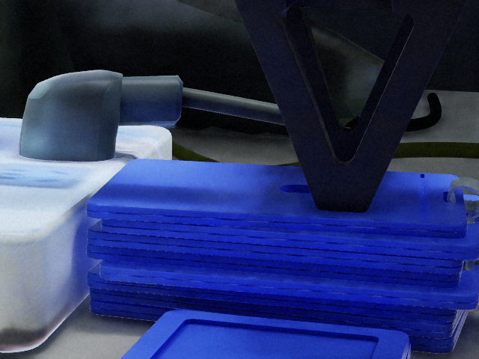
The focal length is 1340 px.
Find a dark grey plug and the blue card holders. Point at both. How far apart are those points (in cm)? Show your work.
Dark grey plug: at (87, 99), depth ≈ 46.0 cm
Blue card holders: at (426, 208), depth ≈ 39.3 cm
Difference in the image plane ≈ 11.3 cm
Depth difference = 46.0 - 39.3 = 6.7 cm
Distance = √(difference in the image plane² + depth difference²) = √(11.3² + 6.7²) = 13.1 cm
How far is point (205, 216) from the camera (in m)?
0.384
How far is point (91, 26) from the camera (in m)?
0.690
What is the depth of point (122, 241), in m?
0.392
